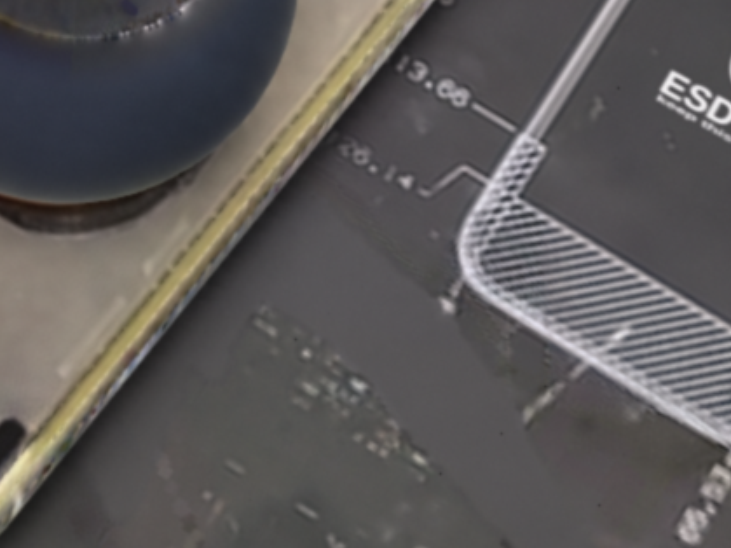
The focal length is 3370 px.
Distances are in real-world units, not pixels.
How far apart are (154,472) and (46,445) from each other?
0.73 inches

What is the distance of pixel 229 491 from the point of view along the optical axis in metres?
0.48

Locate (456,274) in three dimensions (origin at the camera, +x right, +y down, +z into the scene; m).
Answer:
(0.014, 0.000, 0.503)

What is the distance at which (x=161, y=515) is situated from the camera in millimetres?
482

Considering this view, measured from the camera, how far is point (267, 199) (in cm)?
49.5

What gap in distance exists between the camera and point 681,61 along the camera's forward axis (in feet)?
1.72

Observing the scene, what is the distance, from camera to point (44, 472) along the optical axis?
18.64 inches

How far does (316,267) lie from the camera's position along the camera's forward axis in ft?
1.64

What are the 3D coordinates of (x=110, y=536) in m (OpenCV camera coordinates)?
(-0.036, 0.037, 0.480)

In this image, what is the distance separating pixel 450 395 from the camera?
1.628 ft

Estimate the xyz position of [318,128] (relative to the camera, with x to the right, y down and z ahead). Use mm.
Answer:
(-7, -22, 499)

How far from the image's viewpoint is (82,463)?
483mm

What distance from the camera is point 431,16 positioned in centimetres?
51.9
